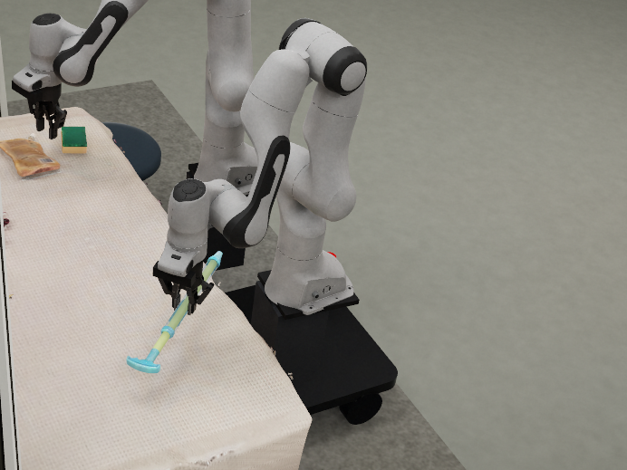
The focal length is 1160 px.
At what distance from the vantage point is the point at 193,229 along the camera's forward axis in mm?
2457

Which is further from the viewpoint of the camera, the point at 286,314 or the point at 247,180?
the point at 247,180

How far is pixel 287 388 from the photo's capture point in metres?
2.611

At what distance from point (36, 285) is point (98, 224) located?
0.946ft

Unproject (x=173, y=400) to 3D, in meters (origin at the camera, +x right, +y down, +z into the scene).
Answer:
(-0.307, 0.363, 2.535)

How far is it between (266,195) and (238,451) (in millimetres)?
546

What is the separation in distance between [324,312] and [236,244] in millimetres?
477

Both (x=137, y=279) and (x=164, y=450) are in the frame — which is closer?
(x=164, y=450)

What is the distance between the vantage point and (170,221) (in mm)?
2462

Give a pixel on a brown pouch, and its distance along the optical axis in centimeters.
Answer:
[24,155], 316.6 centimeters

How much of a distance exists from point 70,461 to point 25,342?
371 mm

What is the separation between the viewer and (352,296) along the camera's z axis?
9.450 ft

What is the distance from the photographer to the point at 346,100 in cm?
253.3

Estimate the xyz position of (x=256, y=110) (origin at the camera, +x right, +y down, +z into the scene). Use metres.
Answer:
(-0.118, -0.259, 2.417)

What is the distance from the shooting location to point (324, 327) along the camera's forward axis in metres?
2.904

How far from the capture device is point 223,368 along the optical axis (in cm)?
263.6

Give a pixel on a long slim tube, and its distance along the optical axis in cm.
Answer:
(144, 367), 248.9 cm

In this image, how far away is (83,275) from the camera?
283.1cm

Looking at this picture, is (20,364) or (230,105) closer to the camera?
(20,364)
